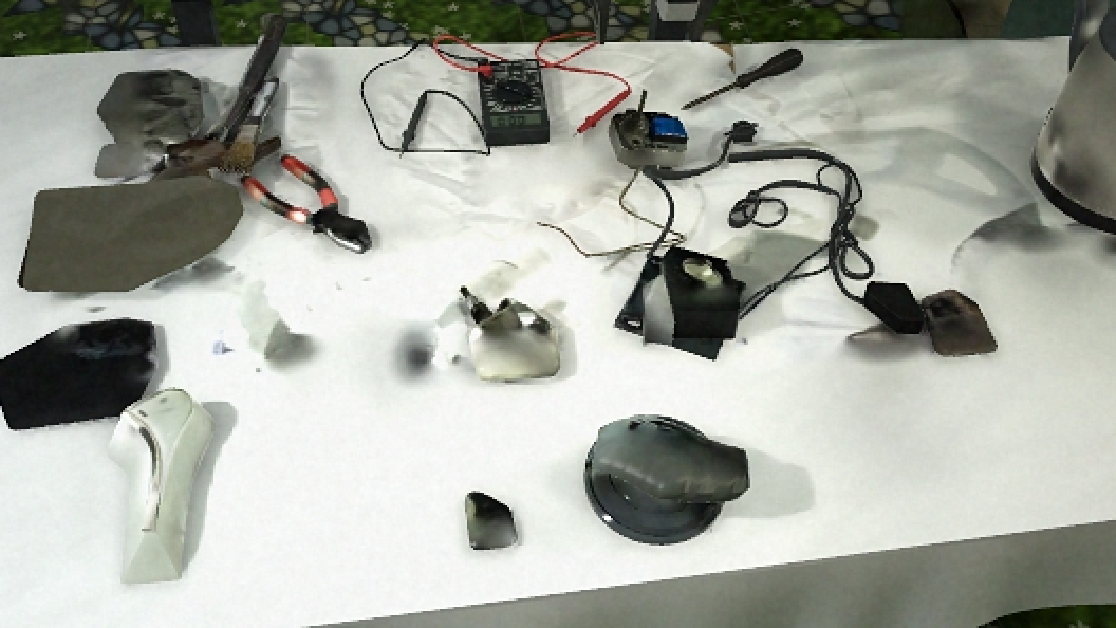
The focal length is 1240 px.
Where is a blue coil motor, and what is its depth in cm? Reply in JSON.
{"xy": [628, 130], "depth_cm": 128.2}
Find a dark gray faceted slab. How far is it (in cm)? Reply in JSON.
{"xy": [165, 119], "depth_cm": 132.3}
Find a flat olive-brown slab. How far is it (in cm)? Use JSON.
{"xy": [189, 223], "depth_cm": 122.1}
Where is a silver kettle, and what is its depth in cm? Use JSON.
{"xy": [1106, 153], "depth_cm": 120.4}
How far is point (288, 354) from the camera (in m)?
1.137
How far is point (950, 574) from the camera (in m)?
1.040
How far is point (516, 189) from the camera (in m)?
1.289
